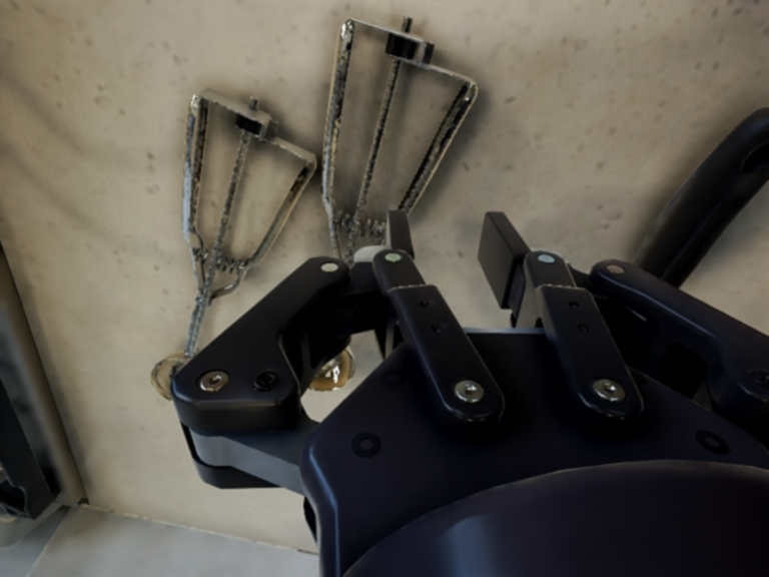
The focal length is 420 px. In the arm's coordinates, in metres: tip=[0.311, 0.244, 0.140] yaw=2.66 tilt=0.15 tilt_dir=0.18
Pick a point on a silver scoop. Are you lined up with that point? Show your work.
Silver scoop: at (406, 42)
Where the gripper would land: (440, 178)
Error right in the image: about -0.021 m
Error up in the image: about 0.060 m
Image right, in the arm's axes = (cos(yaw), sin(yaw)) = (cos(2.66), sin(2.66)) = (-0.886, 0.463)
Image up, in the arm's axes = (-sin(yaw), cos(yaw)) = (-0.463, -0.886)
Move = error right * image right + error up * image up = -0.021 * (-0.886, 0.463) + 0.060 * (-0.463, -0.886) = (-0.009, -0.063) m
Target = tip + move = (0.311, 0.244) + (-0.009, -0.063) = (0.302, 0.181) m
Length of the move = sqrt((-0.009)^2 + (-0.063)^2) = 0.064 m
Lined up (within 0.02 m)? 0.064 >= 0.02, so no
